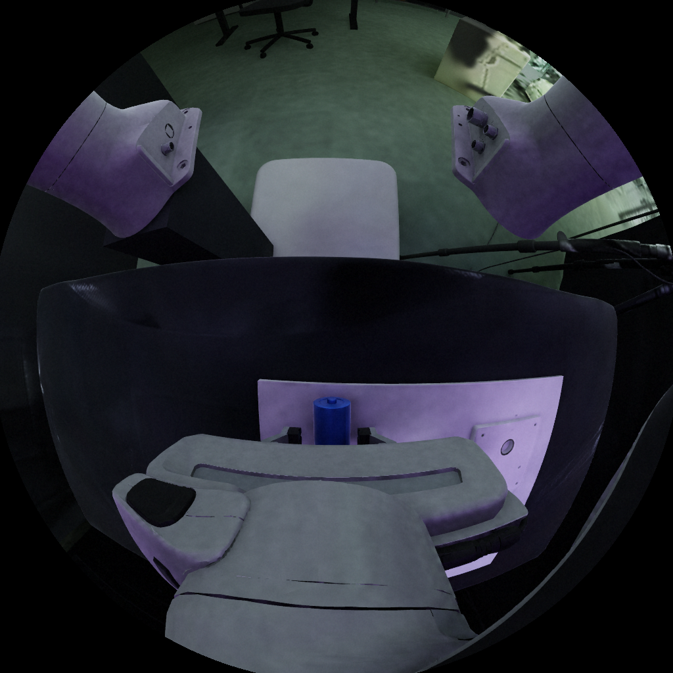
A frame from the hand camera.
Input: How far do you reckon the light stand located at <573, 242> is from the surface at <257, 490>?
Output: 24.0 inches
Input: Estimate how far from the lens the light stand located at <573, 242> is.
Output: The depth is 11.3 inches.
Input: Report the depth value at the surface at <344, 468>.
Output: Depth: 4.5 inches.
